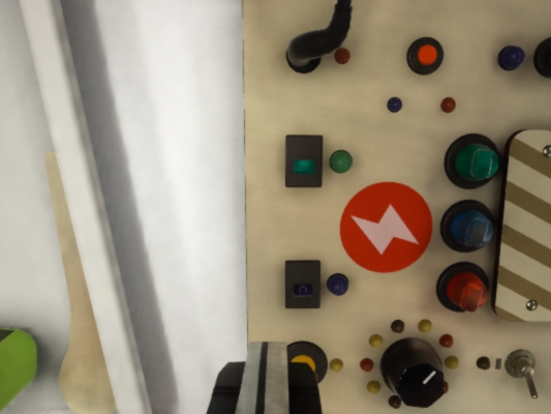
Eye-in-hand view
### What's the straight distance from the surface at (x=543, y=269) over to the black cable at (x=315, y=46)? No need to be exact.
5 in

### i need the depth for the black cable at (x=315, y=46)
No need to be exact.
6 in

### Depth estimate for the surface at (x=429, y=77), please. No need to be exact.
7 in

